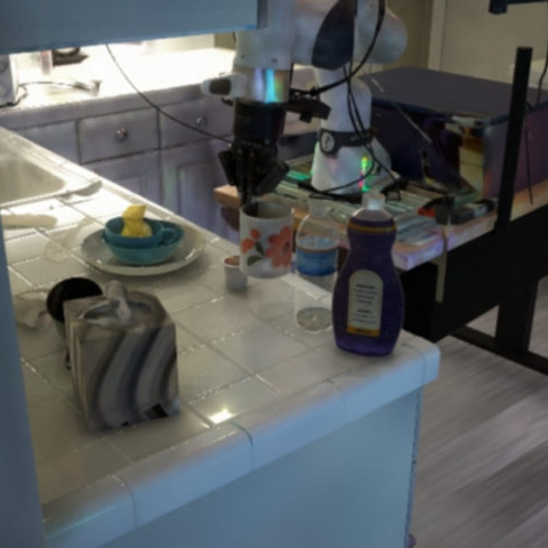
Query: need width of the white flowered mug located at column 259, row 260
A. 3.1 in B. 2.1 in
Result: A
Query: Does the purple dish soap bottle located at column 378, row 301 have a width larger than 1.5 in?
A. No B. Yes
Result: B
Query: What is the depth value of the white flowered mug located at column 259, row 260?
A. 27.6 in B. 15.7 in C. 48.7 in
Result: C
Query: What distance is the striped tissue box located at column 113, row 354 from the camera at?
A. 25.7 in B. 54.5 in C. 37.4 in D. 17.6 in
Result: C
